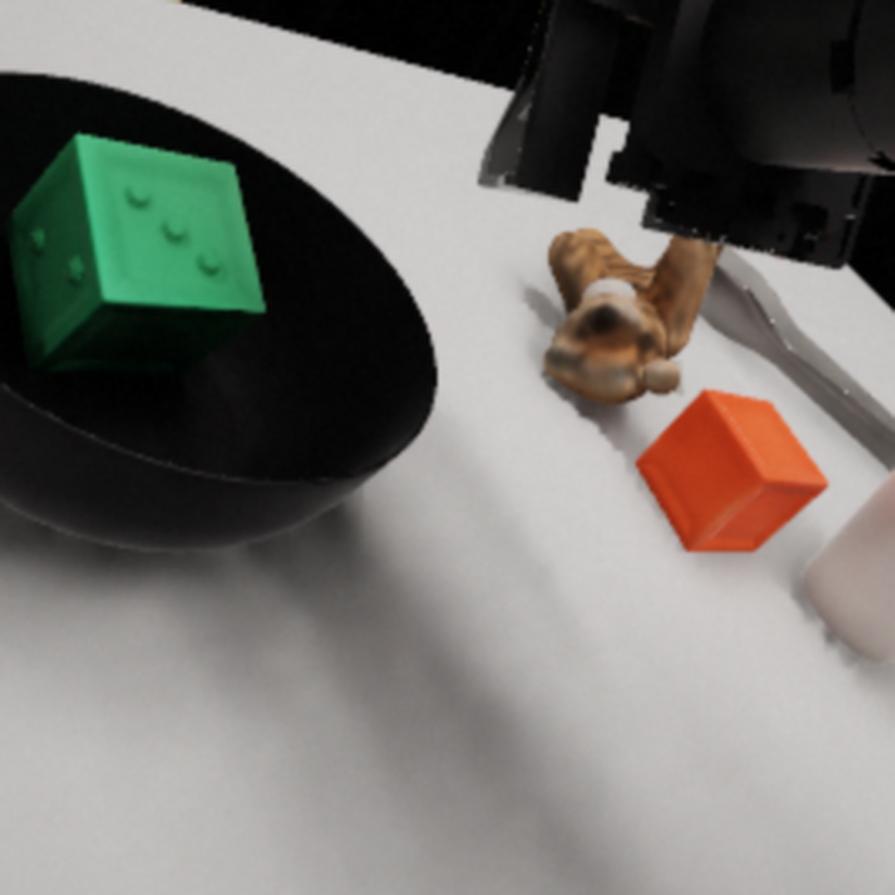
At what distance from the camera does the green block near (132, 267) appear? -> Measured from the camera, the green block near (132, 267) is 11.7 inches away.
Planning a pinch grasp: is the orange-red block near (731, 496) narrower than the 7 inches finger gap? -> yep
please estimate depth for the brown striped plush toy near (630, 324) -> The distance between the lens and the brown striped plush toy near (630, 324) is 19.6 inches.
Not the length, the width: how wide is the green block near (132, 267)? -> The estimated width of the green block near (132, 267) is 3.0 inches.
